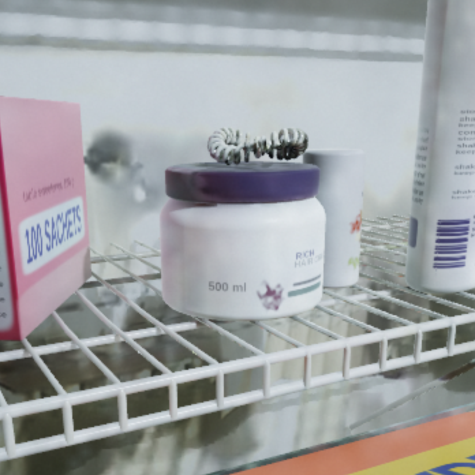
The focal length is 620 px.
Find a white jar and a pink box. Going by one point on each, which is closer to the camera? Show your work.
White jar: at (249, 277), depth ≈ 35.5 cm
Pink box: at (11, 161), depth ≈ 32.1 cm
Depths: 32.1 < 35.5
Closer to the camera: pink box
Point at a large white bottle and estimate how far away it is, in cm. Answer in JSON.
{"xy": [447, 265], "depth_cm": 40.9}
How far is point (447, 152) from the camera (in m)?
0.389
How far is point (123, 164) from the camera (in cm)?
60.3
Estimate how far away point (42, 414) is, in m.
0.633
